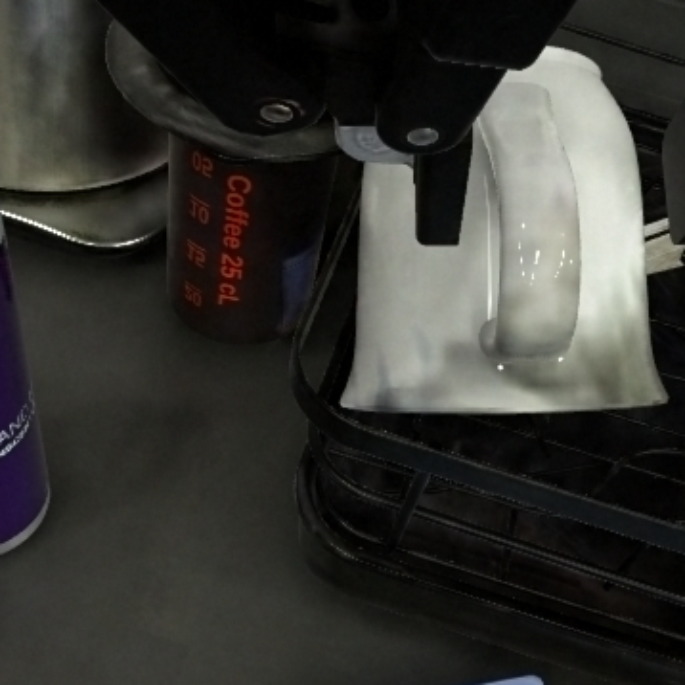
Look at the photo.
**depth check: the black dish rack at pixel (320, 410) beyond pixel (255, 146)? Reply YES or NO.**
NO.

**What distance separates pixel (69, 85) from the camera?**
Approximately 14.3 inches.

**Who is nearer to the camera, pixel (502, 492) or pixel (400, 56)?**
Pixel (400, 56).

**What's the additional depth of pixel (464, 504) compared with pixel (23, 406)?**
Approximately 2.7 inches.

